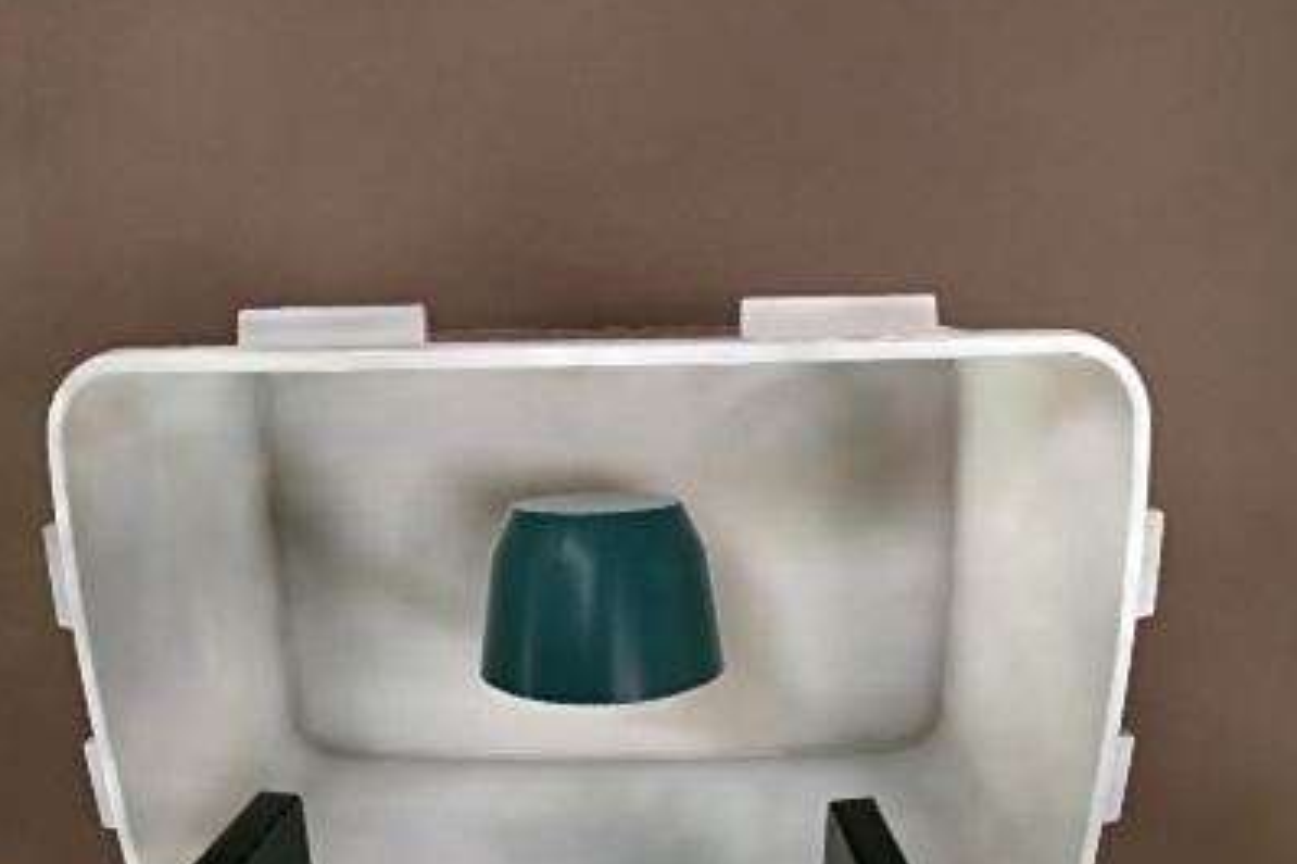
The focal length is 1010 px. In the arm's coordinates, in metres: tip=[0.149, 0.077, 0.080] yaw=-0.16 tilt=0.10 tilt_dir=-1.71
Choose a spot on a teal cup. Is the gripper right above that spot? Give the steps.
Teal cup: pixel (568, 624)
Spot straight below the gripper: (591, 646)
Offset right in the image ≈ -0.005 m
Offset up in the image ≈ 0.005 m
Image right, in the arm's axes = (cos(yaw), sin(yaw)) = (cos(-0.16), sin(-0.16)) = (0.987, -0.159)
Image up, in the arm's axes = (-sin(yaw), cos(yaw)) = (0.159, 0.987)
Move = offset right · image right + offset up · image up = -0.005 · (0.987, -0.159) + 0.005 · (0.159, 0.987) = (-0.004, 0.006) m
Target = tip + move = (0.149, 0.077) + (-0.004, 0.006) = (0.145, 0.083) m
Length of the move = √((-0.004)² + 0.006²) = 0.007 m
Lined up (within 0.02 m)? 0.007 < 0.02, so yes
